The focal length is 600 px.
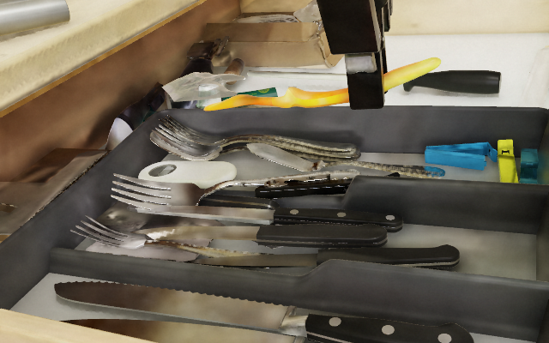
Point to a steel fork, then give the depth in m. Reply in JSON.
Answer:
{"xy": [184, 196], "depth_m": 0.541}

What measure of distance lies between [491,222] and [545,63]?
1.244ft

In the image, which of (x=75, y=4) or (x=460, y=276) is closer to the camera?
(x=460, y=276)

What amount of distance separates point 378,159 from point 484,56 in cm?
33.7

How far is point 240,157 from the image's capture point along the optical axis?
2.057 ft

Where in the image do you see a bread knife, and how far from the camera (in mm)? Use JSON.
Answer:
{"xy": [391, 332], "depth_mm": 363}

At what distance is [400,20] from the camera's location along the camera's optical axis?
0.930 m

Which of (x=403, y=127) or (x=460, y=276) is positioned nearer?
(x=460, y=276)

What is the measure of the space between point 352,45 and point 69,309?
0.292 metres

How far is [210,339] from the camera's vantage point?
0.391 m

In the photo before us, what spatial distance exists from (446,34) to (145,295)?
2.182 ft

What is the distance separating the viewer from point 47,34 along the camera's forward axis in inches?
17.26

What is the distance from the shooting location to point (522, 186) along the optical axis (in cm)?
44.3

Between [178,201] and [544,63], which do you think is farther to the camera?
[544,63]

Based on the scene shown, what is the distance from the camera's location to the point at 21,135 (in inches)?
24.07

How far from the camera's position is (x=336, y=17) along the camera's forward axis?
0.308 metres

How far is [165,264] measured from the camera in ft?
1.519

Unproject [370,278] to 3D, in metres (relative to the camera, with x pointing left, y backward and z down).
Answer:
(-0.063, -0.393, 0.070)

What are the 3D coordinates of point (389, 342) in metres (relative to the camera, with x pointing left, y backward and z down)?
(-0.069, -0.358, 0.102)

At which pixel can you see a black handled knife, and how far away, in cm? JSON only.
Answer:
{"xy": [280, 214], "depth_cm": 48.8}
